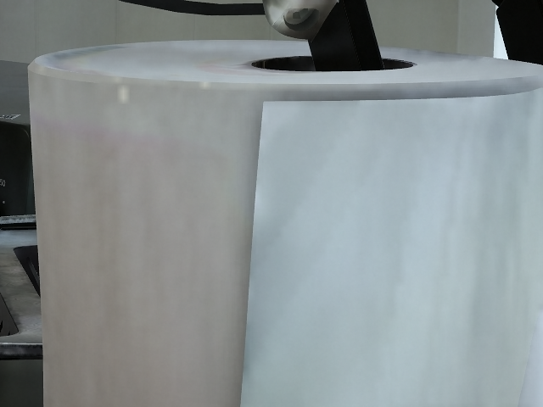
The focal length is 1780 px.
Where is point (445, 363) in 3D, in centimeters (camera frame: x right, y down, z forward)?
(3.8, 3.5, 39.3)

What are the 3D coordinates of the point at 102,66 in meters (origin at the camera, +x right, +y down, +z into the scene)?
(-0.042, -0.034, 0.439)

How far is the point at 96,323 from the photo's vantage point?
16.54 inches

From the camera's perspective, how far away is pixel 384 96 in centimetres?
38.9

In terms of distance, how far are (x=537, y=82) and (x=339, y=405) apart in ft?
0.293

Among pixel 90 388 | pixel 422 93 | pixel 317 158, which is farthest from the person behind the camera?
pixel 90 388

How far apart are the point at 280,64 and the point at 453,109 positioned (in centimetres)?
9.4

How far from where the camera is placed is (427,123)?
37.4 centimetres

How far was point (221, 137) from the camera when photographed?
0.393 metres

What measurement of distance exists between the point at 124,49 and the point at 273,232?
12.3 cm

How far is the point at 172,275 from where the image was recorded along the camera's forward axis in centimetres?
40.4

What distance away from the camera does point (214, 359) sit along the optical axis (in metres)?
0.405

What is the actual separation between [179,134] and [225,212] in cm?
2.0

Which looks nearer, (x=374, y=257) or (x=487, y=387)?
(x=374, y=257)

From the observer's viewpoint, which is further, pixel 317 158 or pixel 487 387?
pixel 487 387

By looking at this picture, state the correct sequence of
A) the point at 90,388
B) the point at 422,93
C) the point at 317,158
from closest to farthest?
the point at 317,158
the point at 422,93
the point at 90,388

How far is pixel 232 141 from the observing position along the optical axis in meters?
0.393

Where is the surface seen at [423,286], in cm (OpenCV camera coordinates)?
(3.3, 1.8, 38.5)

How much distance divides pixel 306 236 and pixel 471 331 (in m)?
0.049

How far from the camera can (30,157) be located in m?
0.875

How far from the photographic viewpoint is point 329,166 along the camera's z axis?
369 mm

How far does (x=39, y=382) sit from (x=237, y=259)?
0.165 metres

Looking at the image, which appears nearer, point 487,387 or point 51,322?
point 487,387
